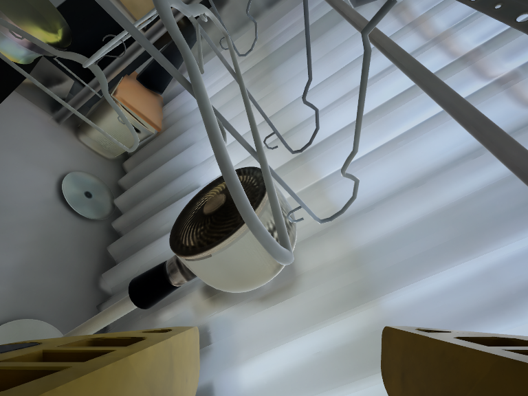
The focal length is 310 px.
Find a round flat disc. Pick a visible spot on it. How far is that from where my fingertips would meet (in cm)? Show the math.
Where the fingertips would meet: at (290, 350), depth: about 7.9 cm
Round flat disc: at (82, 190), depth: about 157.2 cm
Forward = object depth - fingertip depth = 157.2 - 7.9 = 149.3 cm
Right of the fingertips: about -93.9 cm
Down from the fingertips: about -8.0 cm
Total distance = sqrt(forward^2 + right^2 + down^2) = sqrt(149.3^2 + (-93.9)^2 + (-8.0)^2) = 176.6 cm
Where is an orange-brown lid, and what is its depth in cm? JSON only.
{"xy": [129, 98], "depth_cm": 175.9}
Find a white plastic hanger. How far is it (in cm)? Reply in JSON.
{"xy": [284, 252], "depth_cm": 18.3}
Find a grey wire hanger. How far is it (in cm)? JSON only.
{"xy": [309, 73], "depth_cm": 39.7}
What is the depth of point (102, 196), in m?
1.666
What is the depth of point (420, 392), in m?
0.061
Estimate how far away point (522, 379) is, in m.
0.038
